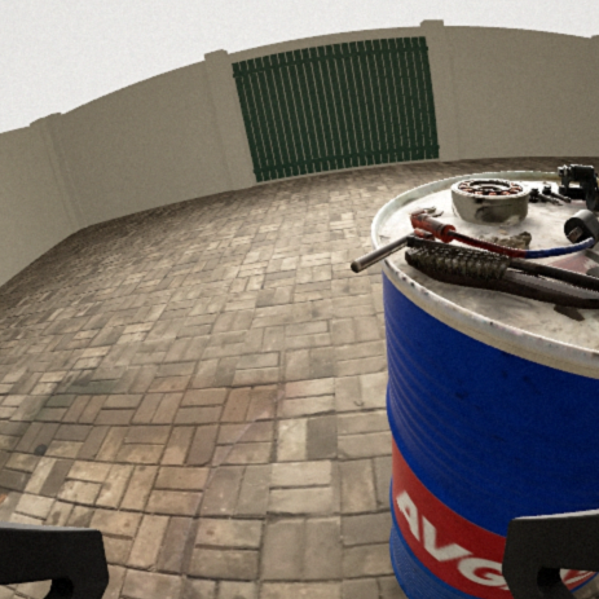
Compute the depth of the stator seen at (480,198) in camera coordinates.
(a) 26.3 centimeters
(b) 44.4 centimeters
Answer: (b)
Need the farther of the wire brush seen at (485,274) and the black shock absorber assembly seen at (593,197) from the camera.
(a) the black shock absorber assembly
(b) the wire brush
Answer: (a)
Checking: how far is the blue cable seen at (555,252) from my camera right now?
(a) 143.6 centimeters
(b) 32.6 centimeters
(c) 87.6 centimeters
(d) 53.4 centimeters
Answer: (b)
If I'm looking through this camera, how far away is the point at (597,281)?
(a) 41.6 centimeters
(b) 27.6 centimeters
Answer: (b)
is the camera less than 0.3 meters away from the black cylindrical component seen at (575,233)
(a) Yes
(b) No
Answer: (b)
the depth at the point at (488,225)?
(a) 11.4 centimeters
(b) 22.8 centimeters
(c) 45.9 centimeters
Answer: (c)
